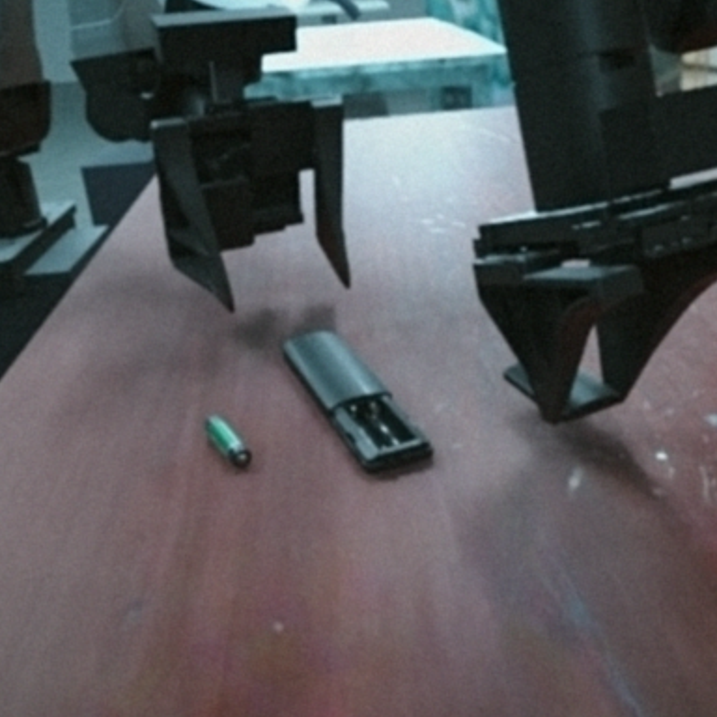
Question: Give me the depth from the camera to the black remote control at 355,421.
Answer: around 44.7 centimeters

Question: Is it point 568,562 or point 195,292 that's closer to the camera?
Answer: point 568,562

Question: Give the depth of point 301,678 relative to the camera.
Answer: around 29.3 centimeters

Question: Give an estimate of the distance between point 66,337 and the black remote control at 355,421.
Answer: around 25.6 centimeters

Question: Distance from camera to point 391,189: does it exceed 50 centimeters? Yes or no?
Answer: yes

